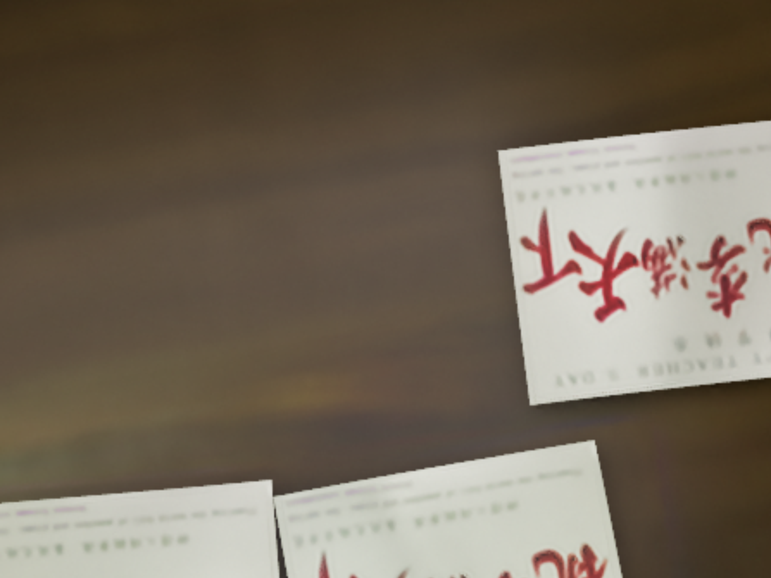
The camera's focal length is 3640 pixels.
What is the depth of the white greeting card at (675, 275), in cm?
127.0
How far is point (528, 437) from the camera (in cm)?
120.9
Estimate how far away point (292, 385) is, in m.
1.212
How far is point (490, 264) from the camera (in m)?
1.224
